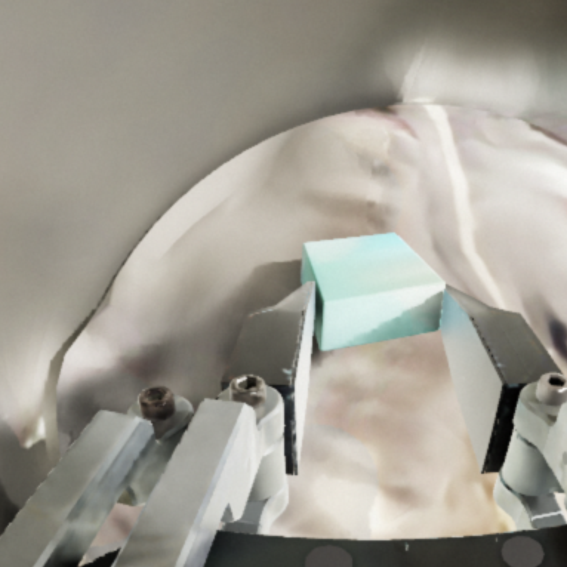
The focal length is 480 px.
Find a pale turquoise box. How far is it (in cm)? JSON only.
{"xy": [367, 283], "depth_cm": 12.5}
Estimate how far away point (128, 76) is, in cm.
15.3
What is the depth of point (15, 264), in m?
0.145
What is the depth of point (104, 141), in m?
0.162
